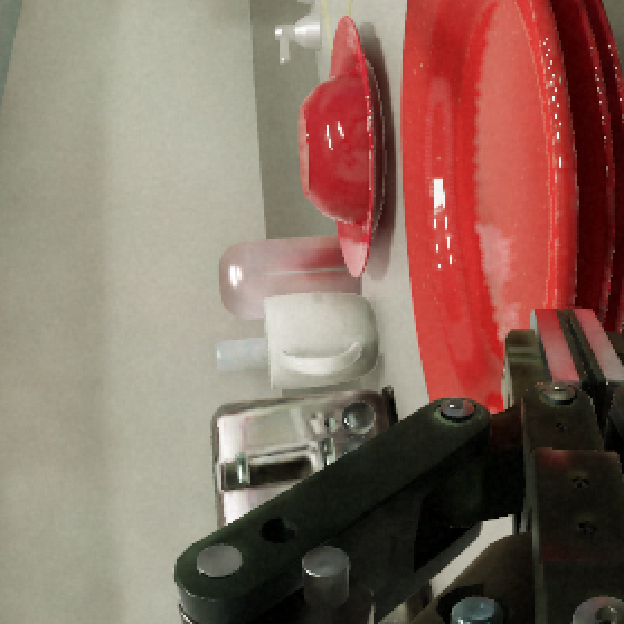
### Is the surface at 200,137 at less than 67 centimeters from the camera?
No.

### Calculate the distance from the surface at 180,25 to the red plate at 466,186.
Around 90.0 centimeters.

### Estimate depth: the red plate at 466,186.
Around 34.8 centimeters.

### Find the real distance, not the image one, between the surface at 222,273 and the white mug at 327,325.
Around 15.9 centimeters.

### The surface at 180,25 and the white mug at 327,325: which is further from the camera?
The surface at 180,25.

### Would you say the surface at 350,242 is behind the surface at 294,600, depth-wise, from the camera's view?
Yes.

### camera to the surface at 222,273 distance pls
Around 80.0 centimeters.

